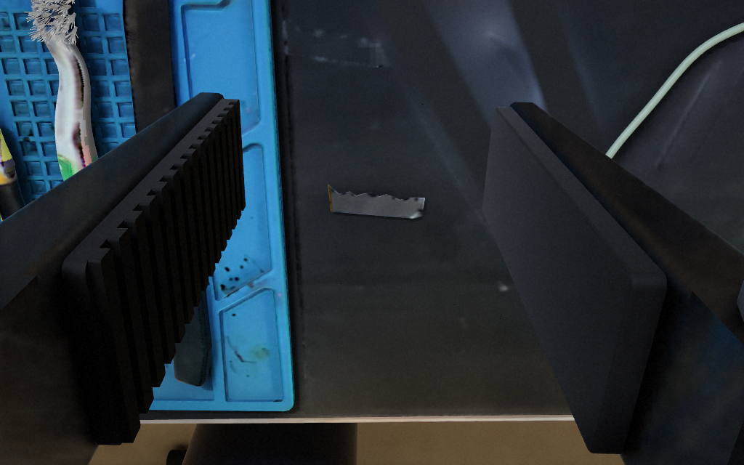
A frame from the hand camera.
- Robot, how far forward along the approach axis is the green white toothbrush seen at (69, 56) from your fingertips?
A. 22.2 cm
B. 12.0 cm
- B
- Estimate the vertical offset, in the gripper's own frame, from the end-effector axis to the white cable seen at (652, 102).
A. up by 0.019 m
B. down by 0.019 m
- B
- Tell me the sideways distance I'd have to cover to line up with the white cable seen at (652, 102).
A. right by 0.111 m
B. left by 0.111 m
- A
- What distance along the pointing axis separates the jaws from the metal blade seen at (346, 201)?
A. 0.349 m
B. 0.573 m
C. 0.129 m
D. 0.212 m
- C
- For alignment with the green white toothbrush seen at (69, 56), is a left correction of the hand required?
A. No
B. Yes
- B
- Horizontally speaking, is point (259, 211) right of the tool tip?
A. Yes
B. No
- B
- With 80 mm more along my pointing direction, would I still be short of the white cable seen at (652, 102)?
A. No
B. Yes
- B
